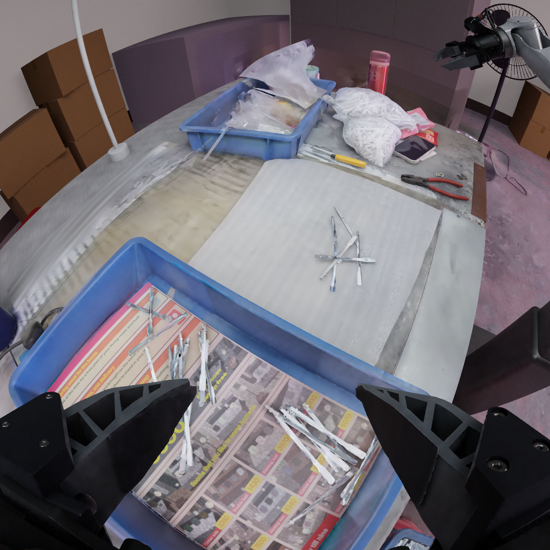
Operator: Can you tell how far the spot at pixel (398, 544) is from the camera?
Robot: About 274 mm.
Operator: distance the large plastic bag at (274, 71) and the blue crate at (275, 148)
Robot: Best guess: 369 mm.
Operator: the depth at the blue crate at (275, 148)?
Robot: 547 mm or so.
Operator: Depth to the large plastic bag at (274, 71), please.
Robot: About 685 mm from the camera.
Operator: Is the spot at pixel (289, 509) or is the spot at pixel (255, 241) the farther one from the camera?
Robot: The spot at pixel (255, 241), it's more distant.
